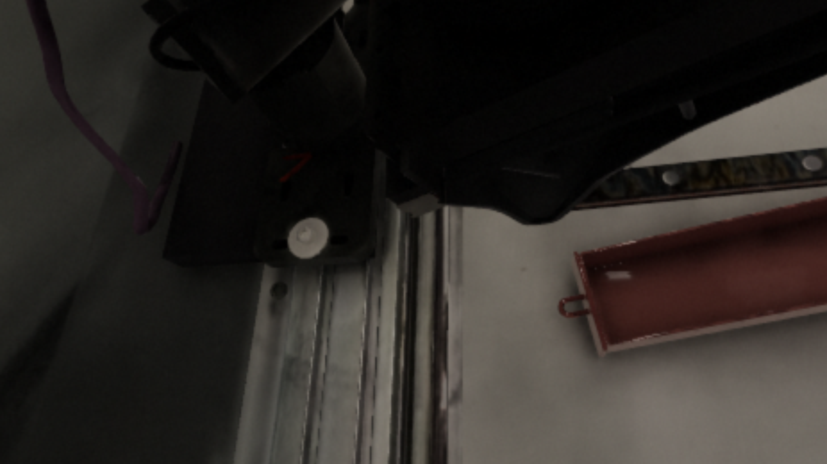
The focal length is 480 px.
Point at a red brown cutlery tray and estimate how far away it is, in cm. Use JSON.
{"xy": [727, 265], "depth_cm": 23.5}
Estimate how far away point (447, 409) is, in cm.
25.8
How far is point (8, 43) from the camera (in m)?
0.48
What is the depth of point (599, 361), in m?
0.24
